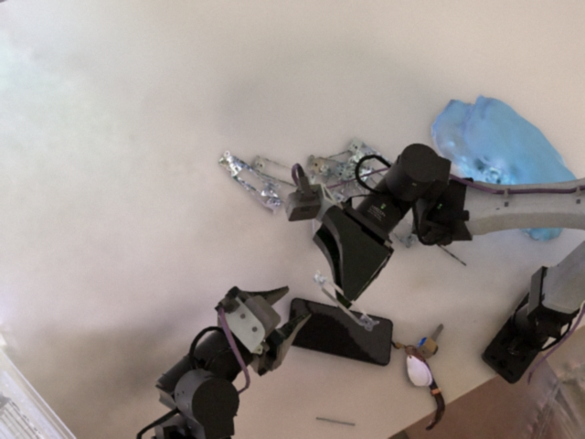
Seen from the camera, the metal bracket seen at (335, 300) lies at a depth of 5.5 ft.
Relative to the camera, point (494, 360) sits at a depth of 6.6 ft.
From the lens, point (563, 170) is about 7.1 ft away.
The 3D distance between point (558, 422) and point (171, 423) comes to 3.2 ft.
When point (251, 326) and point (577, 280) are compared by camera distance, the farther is point (577, 280).
